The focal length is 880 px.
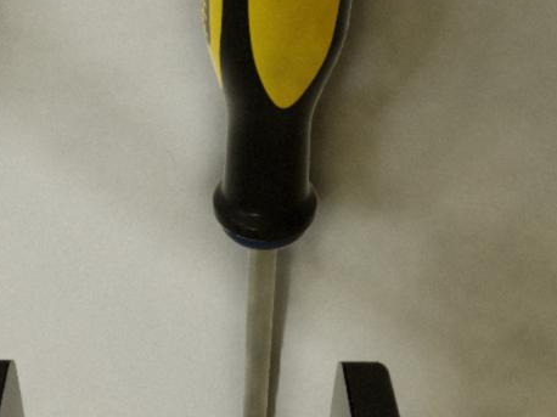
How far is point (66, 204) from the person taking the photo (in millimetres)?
207

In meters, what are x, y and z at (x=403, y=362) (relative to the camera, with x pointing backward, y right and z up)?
(-0.244, 0.034, -0.043)

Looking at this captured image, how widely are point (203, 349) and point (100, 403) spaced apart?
0.120 ft

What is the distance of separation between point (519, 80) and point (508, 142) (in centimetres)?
1.5

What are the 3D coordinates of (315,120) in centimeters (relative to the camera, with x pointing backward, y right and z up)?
(-19.9, 0.8, 1.9)

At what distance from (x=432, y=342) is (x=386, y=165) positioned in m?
0.059

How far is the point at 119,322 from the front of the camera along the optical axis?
0.752 feet

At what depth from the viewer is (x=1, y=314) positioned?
0.738ft

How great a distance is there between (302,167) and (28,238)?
0.239ft

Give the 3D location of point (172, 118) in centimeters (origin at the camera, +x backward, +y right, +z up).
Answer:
(-19.6, -2.4, 2.0)

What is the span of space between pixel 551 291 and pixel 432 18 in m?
0.084

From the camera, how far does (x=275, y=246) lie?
0.193 metres

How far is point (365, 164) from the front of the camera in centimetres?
20.7

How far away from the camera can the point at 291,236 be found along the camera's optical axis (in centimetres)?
19.1

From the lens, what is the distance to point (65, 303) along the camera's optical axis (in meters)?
0.224

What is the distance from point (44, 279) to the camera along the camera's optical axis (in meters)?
0.219

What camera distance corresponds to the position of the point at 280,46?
0.159 meters
